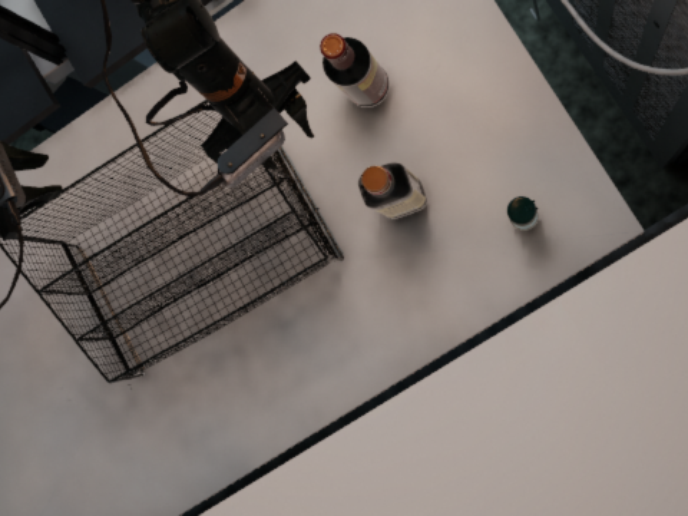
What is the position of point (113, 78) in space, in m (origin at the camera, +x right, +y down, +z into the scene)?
(-0.418, -0.327, 1.878)

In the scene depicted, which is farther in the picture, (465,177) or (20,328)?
(20,328)

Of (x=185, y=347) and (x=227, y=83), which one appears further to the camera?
(x=185, y=347)

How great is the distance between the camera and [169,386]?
1536 mm

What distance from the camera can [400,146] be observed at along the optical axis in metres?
1.481

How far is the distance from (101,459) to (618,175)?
3.930ft

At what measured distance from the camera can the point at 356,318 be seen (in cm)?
148.3

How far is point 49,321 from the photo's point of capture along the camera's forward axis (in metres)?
1.580

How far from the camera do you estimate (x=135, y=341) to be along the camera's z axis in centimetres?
155.0

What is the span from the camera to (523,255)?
1440 mm

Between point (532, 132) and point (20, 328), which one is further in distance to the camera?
point (20, 328)

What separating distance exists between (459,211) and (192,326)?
1.354ft

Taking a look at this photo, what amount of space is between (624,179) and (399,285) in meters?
0.859

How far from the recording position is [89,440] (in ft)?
5.112

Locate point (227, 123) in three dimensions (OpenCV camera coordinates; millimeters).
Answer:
(-132, -152, 1174)

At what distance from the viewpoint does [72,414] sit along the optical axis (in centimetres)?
156.5

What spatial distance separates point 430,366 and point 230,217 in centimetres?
74.8
